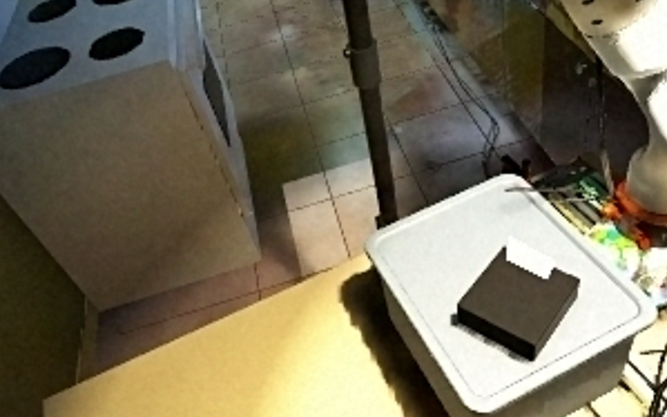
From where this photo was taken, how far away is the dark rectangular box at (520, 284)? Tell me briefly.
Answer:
0.80 metres, roughly.
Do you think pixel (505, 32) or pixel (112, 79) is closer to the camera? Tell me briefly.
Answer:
It looks like pixel (112, 79) is nearer.
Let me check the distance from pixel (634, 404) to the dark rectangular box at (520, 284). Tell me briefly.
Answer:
Around 0.30 metres, point to point.
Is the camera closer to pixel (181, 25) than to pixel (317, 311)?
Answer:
no
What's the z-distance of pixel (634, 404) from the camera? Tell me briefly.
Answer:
Close to 0.91 metres.
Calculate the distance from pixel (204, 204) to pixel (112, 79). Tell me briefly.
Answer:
That's roughly 0.54 metres.
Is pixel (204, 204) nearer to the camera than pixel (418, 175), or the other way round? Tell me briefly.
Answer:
Pixel (204, 204) is closer to the camera.
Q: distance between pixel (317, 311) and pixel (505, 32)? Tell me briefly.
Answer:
Somewhere around 1.58 metres.
